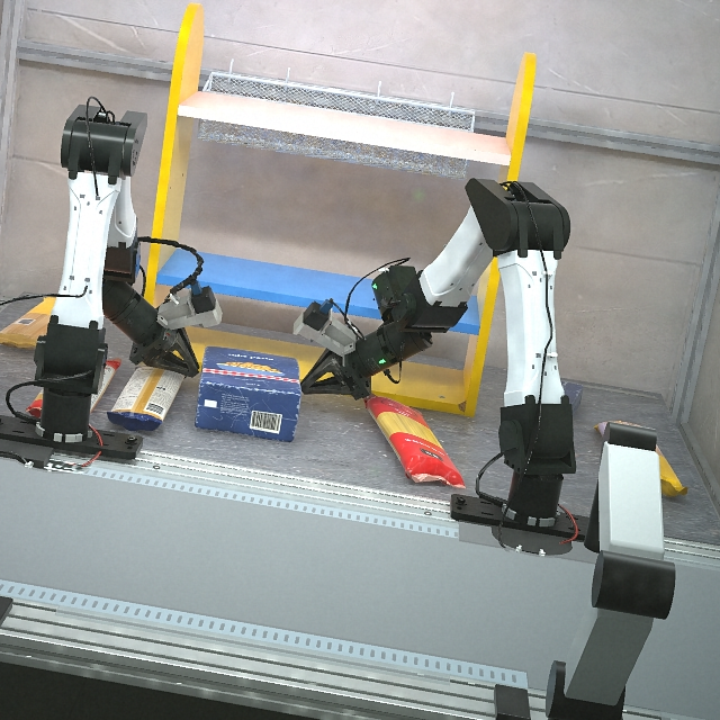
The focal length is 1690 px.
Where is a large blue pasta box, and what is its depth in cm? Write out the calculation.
Position in the image: (254, 389)
Endpoints: (199, 385), (300, 401)
Size in pixels = sqrt((300 - 199)**2 + (401 - 385)**2) = 102 px
Physical size ~ 14.0 cm
Distance = focal length * physical size / size in pixels = 1690 * 14.0 / 102 = 232.0 cm
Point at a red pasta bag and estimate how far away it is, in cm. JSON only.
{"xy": [419, 447], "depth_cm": 229.2}
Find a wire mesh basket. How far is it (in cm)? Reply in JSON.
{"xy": [226, 137], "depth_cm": 278.8}
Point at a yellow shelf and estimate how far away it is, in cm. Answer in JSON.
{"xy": [246, 110], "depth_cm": 255.4}
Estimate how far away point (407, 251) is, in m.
2.863
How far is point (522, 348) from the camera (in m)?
2.111
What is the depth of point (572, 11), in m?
2.734
